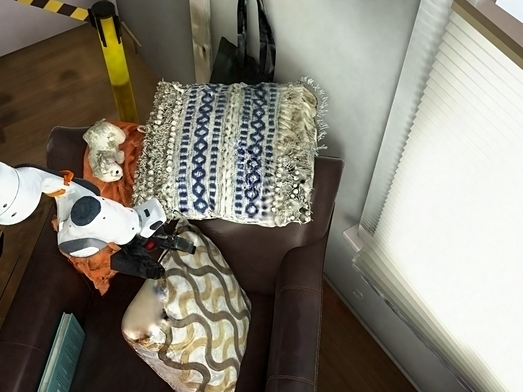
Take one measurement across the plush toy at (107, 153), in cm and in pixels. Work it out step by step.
Actual size ≈ 17.2 cm
Edges: (100, 120), (114, 180)
Apparent size = √((114 − 100)² + (180 − 120)²) = 62 px
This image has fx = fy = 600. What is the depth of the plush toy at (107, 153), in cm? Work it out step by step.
Distance = focal length × actual size / apparent size = 600 × 17.2 / 62 = 166.5 cm
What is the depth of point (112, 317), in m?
1.82
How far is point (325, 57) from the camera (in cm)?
170.1
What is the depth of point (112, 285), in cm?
191.6
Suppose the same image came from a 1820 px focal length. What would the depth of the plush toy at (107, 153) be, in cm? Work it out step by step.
Distance = focal length × actual size / apparent size = 1820 × 17.2 / 62 = 504.9 cm
